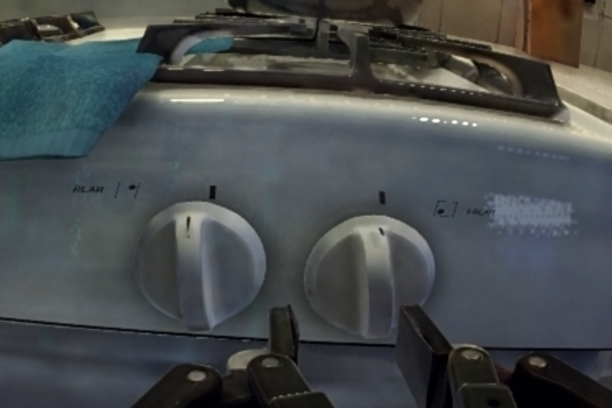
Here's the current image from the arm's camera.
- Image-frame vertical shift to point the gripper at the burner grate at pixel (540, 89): Up.
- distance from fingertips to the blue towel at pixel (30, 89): 0.155 m.
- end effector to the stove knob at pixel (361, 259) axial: 0.036 m.
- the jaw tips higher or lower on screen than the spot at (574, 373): Higher.
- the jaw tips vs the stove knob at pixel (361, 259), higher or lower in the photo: Lower.
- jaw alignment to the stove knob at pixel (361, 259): 0.012 m to the right, 0.014 m up.
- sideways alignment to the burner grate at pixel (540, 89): 0.136 m to the right.
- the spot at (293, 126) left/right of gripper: Left.
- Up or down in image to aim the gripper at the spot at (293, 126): Up.
